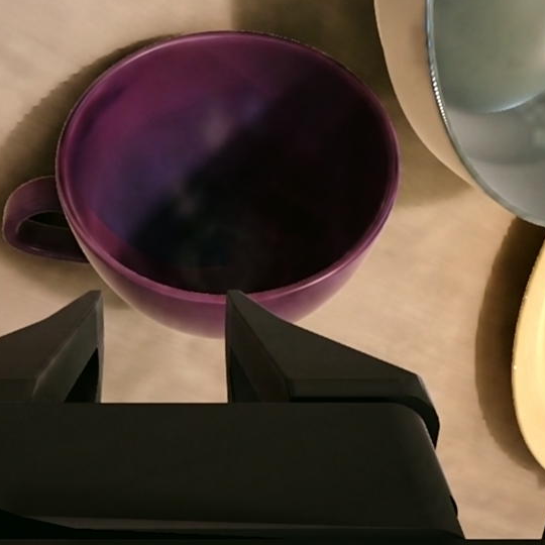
Along the gripper's pointing direction, the purple cup located at (185,182) lies ahead of the fingertips by 123 millimetres.
Counting only the direction the gripper points, pixel (429,208) is ahead of the jaw tips by 170 millimetres.
The along-axis distance from the fingertips to pixel (496,165) works out to 135 millimetres.
With respect to the fingers, pixel (496,165) is located on the right.
